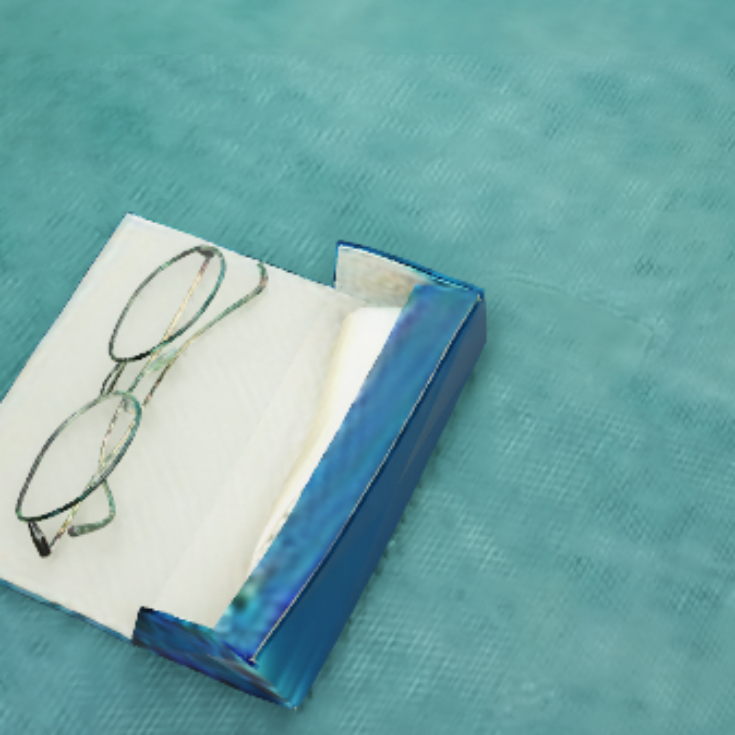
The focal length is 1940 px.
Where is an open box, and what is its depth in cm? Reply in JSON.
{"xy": [164, 594], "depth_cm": 65.6}
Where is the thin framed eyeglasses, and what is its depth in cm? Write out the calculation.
Location: (179, 286)
Edge pixels: (33, 543), (222, 254)
Size in the image = √((222 − 33)² + (543 − 254)²) = 345 px
True size ≈ 12.3 cm
Distance = focal length × true size / size in the image = 1940 × 12.3 / 345 = 69.2 cm
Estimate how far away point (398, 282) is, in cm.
71.8
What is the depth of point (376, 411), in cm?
67.0
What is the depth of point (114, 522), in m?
0.672
